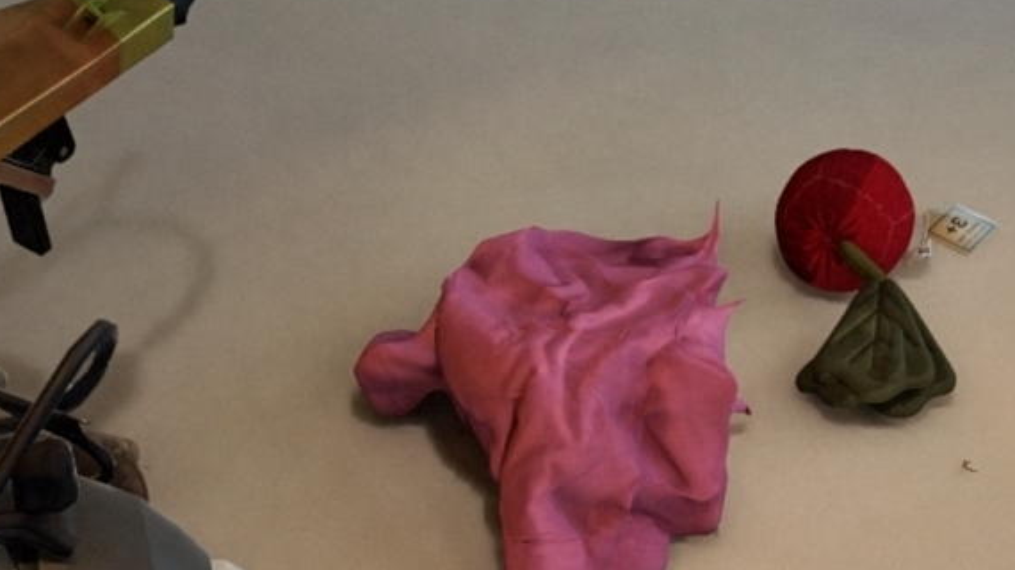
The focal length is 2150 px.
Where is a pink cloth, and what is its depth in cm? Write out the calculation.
Position in the image: (602, 373)
Edges: (503, 235), (688, 535)
Size in pixels = sqrt((688 - 503)**2 + (535 - 235)**2) = 352 px
True size ~ 19.0 cm
Depth = focal length * true size / size in pixels = 2150 * 19.0 / 352 = 116.1 cm
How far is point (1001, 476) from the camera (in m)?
1.113
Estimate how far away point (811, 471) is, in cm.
112.1
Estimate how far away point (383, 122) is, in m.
1.370
